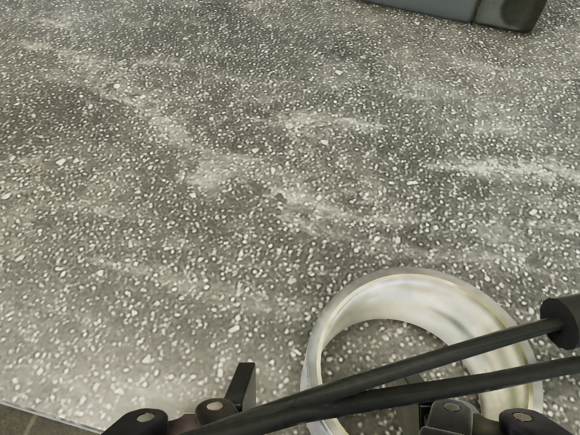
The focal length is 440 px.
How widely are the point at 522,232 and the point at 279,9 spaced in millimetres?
272

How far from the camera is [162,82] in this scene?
13.06 inches

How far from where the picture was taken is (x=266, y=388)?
216mm

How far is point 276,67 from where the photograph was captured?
33.9 cm

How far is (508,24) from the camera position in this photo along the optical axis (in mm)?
354

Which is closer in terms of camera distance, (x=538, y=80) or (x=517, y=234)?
(x=517, y=234)

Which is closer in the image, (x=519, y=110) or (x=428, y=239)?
(x=428, y=239)

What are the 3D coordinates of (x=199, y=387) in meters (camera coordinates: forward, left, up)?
(0.216, 0.043, -0.081)

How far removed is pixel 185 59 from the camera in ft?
1.14

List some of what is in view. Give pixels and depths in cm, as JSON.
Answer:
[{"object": "grey ring", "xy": [416, 300], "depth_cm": 20.8}]

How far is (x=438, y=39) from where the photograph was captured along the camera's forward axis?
14.03 inches

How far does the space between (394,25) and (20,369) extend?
355 millimetres

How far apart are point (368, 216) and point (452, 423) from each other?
0.500 feet

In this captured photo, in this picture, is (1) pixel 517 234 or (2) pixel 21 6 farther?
(2) pixel 21 6

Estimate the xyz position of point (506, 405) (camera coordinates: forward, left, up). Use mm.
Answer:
(181, -88, -76)

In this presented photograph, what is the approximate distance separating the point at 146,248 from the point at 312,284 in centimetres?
9.7

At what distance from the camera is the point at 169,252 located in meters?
0.26

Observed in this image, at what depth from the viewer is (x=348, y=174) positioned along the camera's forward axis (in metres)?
0.28
